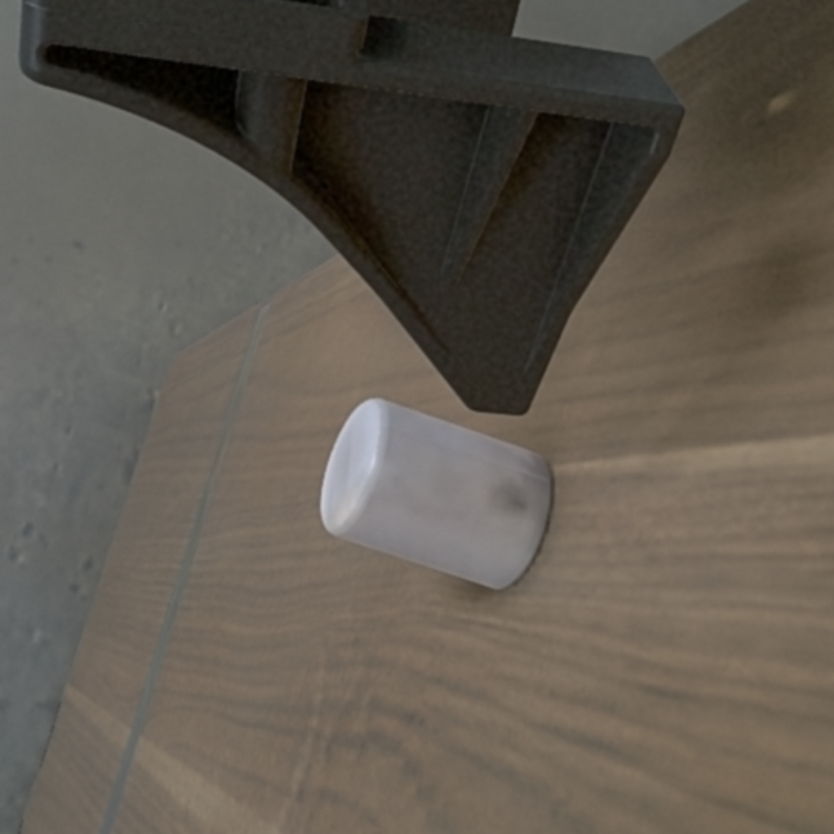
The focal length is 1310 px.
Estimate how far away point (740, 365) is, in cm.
24.9
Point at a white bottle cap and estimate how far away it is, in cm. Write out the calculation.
Pixel: (425, 511)
Endpoints: (329, 457), (544, 529)
Span in pixels = √((544 − 329)² + (529 − 457)²) = 227 px
Real span ≈ 5.3 cm
Depth = focal length × real span ÷ span in pixels = 1310 × 5.3 ÷ 227 = 30.6 cm
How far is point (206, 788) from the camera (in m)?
0.468
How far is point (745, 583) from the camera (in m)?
0.225
